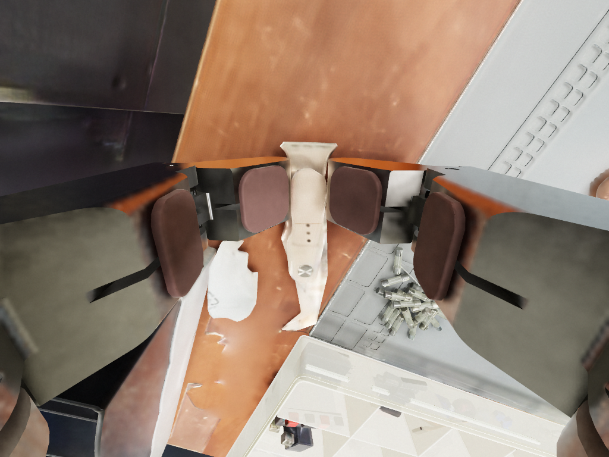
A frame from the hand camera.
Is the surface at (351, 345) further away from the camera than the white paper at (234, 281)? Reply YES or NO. YES.
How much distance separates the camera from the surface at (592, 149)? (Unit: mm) About 143 millimeters.
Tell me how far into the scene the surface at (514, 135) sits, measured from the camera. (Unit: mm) About 141 millimeters.
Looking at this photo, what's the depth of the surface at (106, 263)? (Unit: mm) About 50 millimeters.
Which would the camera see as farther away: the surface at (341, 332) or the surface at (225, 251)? The surface at (341, 332).
